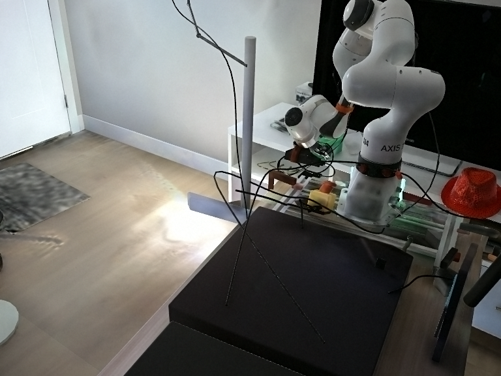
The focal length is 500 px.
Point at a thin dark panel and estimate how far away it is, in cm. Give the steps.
Position in the image: (446, 326)
Edge pixels: (432, 360), (474, 242)
Size in the image = sqrt((474 - 432)^2 + (360 - 242)^2) = 125 px
Actual size ≈ 25.4 cm
Distance = focal length * actual size / size in the image = 500 * 25.4 / 125 = 101.6 cm
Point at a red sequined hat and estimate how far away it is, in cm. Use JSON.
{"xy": [479, 202], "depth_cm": 172.1}
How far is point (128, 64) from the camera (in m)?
3.276
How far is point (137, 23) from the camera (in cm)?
307.7
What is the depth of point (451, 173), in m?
1.979
